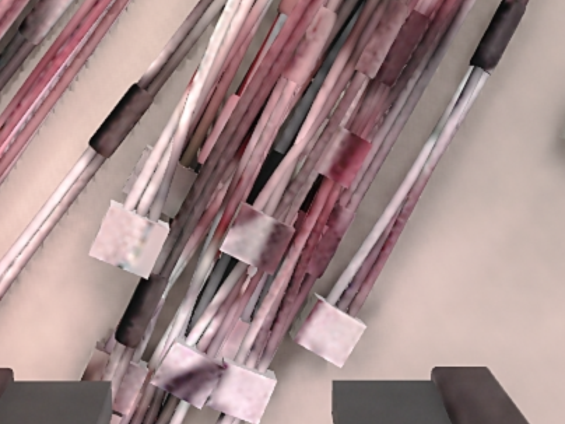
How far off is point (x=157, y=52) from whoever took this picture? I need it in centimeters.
11.6 centimeters
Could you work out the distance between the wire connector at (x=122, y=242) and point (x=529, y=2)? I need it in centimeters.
5.9 centimeters
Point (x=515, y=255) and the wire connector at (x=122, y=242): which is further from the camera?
Point (x=515, y=255)
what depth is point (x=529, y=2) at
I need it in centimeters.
12.1 centimeters
